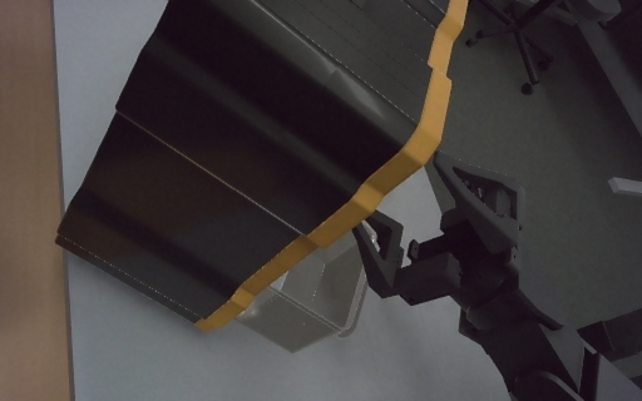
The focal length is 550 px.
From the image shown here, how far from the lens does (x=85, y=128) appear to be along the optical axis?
53.9 cm

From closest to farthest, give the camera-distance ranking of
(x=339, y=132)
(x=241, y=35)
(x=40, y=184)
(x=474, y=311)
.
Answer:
(x=241, y=35)
(x=339, y=132)
(x=474, y=311)
(x=40, y=184)

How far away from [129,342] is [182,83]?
27.1 cm

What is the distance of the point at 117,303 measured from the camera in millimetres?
473

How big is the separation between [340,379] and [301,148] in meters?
0.34

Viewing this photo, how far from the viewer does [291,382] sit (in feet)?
1.73

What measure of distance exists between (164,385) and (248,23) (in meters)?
0.33

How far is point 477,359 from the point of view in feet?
2.25

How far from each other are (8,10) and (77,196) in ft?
1.04

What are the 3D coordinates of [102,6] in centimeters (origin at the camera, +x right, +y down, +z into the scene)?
(-24.9, -22.0, 62.6)

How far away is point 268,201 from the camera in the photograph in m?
0.33

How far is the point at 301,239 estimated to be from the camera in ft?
1.17

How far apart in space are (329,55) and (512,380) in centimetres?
35.0

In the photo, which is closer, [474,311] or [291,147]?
[291,147]

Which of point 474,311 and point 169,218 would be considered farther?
point 474,311

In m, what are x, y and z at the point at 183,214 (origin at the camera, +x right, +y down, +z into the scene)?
(-0.093, 0.010, 0.372)

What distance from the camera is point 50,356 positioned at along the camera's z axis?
0.44 m

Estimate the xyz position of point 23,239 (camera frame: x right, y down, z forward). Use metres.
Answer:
(-0.257, 0.034, 0.474)

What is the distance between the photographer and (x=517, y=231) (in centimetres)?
38.1

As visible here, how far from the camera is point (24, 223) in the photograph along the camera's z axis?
0.48 meters

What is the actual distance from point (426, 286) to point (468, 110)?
1963mm

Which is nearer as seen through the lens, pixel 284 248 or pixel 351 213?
pixel 351 213

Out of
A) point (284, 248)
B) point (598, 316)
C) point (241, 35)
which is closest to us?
point (241, 35)
